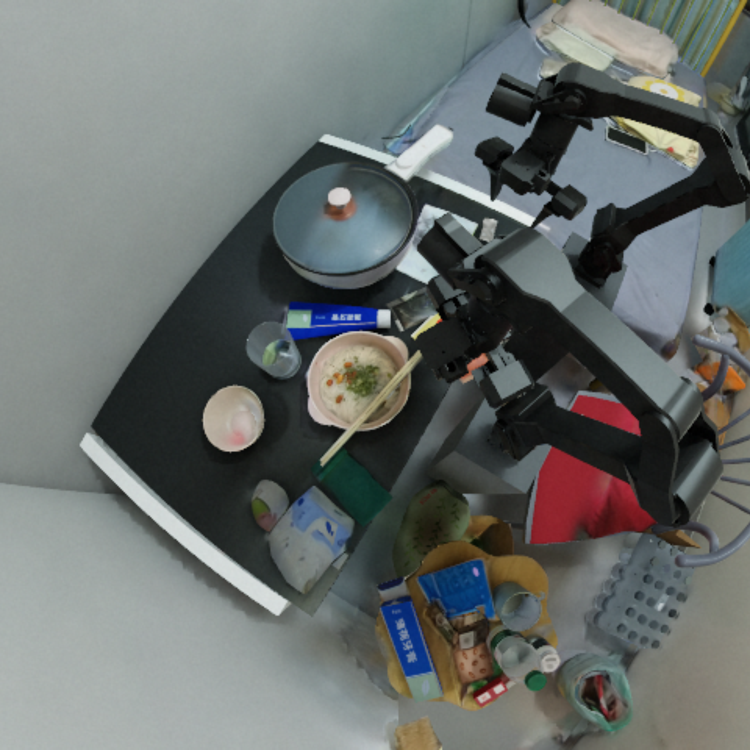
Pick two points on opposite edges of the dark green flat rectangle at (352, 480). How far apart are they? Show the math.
True size ≈ 7.0 cm
Edges: (334, 499), (365, 468)
Size in the image = √((365 − 334)² + (499 − 468)²) = 44 px
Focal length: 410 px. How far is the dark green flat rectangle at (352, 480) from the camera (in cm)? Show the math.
Depth = focal length × true size ÷ size in the image = 410 × 7.0 ÷ 44 = 65.2 cm
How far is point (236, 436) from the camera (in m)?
0.660
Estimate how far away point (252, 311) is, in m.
0.729
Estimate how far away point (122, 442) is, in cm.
66.3
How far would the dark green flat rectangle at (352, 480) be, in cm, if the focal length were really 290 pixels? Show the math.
Depth = focal length × true size ÷ size in the image = 290 × 7.0 ÷ 44 = 46.1 cm
